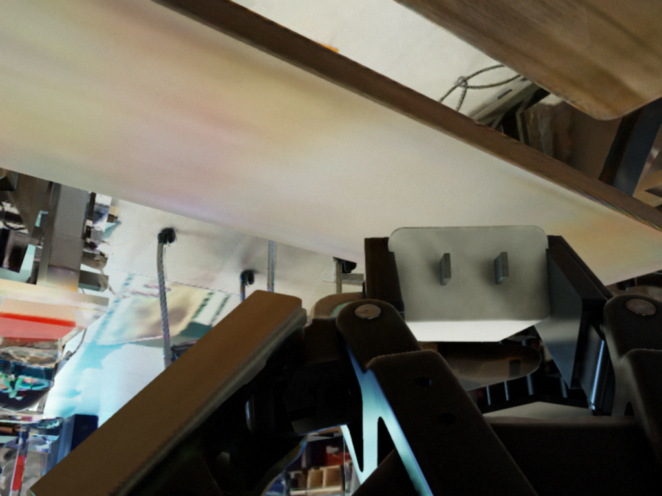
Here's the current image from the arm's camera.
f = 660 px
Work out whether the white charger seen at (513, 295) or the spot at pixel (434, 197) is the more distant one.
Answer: The spot at pixel (434, 197).
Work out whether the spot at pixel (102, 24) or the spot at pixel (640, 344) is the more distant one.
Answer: The spot at pixel (102, 24).
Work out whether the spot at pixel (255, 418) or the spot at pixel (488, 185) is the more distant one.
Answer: The spot at pixel (488, 185).
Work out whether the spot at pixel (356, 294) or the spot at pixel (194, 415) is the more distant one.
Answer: The spot at pixel (356, 294).
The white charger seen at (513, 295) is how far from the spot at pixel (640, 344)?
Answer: About 43 mm.
